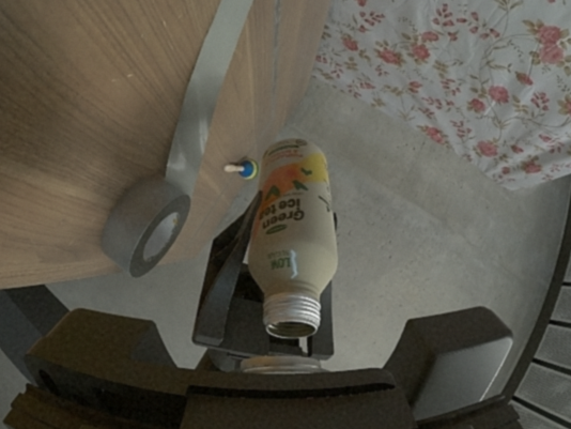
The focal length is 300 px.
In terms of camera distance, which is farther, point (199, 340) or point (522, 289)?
point (522, 289)

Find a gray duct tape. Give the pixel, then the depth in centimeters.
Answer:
(144, 223), 30.7 centimeters

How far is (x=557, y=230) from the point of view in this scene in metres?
1.138

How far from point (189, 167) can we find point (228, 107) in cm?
15.2

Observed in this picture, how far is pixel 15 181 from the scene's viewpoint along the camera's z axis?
5.81 inches

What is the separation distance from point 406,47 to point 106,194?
738 millimetres

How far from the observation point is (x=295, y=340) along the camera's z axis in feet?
0.831

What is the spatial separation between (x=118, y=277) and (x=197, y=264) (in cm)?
31.6

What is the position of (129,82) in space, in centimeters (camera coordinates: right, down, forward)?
(-13.4, -10.9, 21.1)

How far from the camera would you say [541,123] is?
53.5 centimetres

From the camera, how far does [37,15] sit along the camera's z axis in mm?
94

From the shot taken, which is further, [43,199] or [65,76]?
[43,199]

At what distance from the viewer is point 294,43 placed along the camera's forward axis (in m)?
0.559

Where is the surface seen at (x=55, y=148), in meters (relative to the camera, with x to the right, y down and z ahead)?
(-0.173, -0.045, 0.172)

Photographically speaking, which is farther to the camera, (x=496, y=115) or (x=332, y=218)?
(x=496, y=115)

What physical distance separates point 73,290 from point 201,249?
57.6 cm

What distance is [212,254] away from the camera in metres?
0.264

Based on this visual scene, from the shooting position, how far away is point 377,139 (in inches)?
42.83
